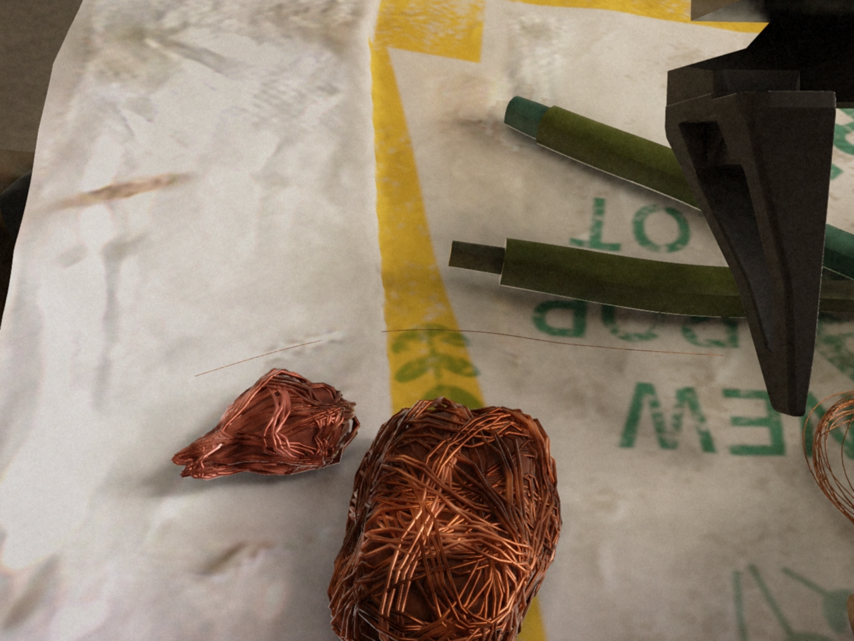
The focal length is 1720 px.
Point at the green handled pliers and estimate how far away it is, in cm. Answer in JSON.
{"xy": [661, 279], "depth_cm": 45.6}
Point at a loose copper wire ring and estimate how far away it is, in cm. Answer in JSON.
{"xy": [815, 465], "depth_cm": 41.8}
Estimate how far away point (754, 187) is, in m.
0.379
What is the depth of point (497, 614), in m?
0.336
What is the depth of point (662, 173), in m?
0.505
